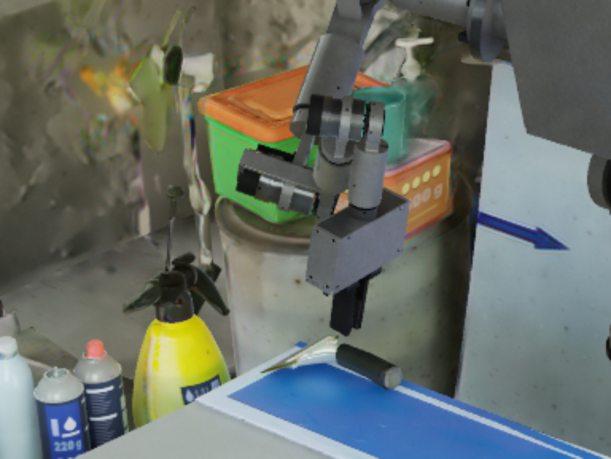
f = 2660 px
Q1. How far does the spray can seen at 59,424 lie from the point of view of this shot?
A1. about 3.50 m

Q2. How far does pixel 538,241 lie from the point of view of this shot?
A2. about 4.47 m

Q3. How far does pixel 419,145 lie from the point of view of this shot?
A3. about 4.62 m

Q4. How far does pixel 562,168 lie from the point of view of this shot?
A4. about 4.42 m

